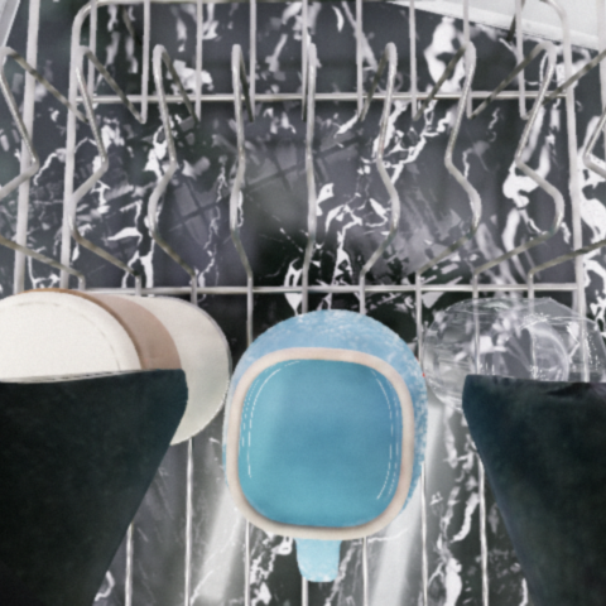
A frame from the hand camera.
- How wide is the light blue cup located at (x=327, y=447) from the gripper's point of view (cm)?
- 6.7 centimeters.
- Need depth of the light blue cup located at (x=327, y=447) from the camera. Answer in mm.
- 111 millimeters.
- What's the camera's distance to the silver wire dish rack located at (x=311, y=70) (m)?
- 0.155 meters.
